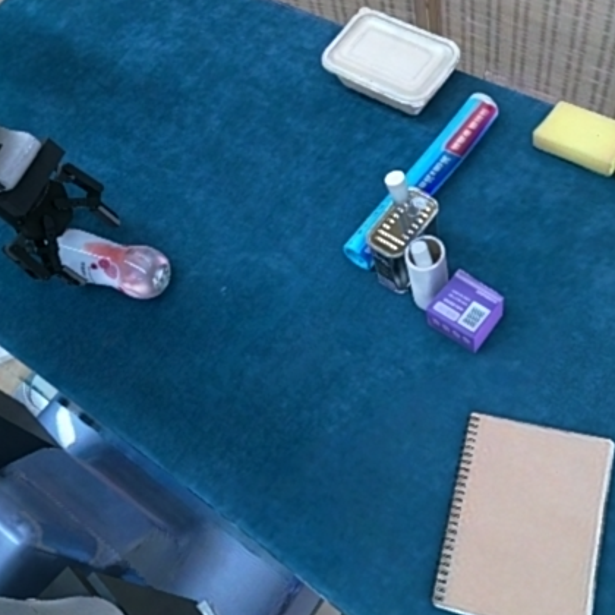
The real-world distance between pixel x=522, y=220 and the blue cling film roll located at x=476, y=119 is approximately 15.7 centimeters.
The depth of the brown spiral notebook located at x=514, y=567 is 71.9 centimeters.
Measured from the camera, the purple box located at x=476, y=309 is 82.2 centimeters away.
Looking through the camera, pixel x=303, y=420 is about 85.6 centimeters away.
The blue cling film roll located at x=476, y=119 lies at roughly 96.0 centimeters from the camera.
The depth of pixel x=522, y=220 is 91.7 centimeters.
Looking through the camera, pixel x=38, y=372 is about 97.1 centimeters away.
